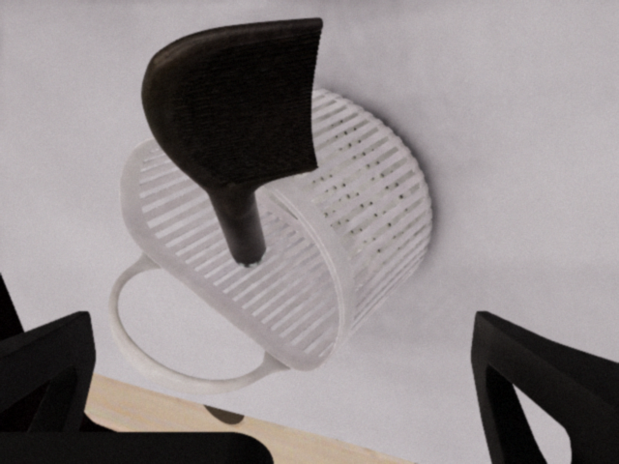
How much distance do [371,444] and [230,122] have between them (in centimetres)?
31.0

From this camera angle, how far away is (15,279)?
0.70m

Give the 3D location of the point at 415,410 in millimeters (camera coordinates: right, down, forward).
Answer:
(64, 108, 442)

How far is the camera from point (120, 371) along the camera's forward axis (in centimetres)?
64.8

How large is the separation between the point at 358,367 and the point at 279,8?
22.0 cm

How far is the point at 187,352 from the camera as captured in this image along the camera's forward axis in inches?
22.40

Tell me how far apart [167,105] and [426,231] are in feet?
0.61

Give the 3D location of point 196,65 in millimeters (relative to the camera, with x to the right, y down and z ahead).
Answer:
(-30, -45, 196)

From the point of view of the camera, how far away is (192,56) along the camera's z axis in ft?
0.62

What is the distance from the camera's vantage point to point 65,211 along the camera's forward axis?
0.59 meters

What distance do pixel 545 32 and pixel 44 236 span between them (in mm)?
474

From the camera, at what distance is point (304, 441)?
1.858ft

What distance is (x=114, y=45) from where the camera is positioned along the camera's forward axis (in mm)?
472

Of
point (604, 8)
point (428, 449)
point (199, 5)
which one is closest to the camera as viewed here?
point (604, 8)

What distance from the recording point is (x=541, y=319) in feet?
1.18

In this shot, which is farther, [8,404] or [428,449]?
[428,449]

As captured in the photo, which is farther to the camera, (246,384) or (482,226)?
(482,226)
